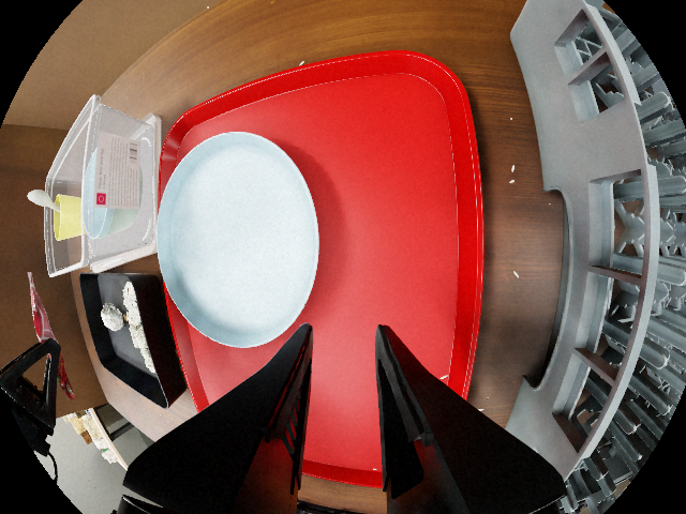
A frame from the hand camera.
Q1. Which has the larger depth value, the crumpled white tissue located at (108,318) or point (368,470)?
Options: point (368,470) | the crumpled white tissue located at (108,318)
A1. the crumpled white tissue located at (108,318)

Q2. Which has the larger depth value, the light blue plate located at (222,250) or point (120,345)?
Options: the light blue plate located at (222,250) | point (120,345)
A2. point (120,345)

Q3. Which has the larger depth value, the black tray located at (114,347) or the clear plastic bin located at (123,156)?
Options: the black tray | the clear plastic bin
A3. the black tray

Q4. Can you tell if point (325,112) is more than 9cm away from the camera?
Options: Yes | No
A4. Yes

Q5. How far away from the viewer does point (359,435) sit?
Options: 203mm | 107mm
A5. 203mm

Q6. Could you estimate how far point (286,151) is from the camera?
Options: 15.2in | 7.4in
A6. 7.4in

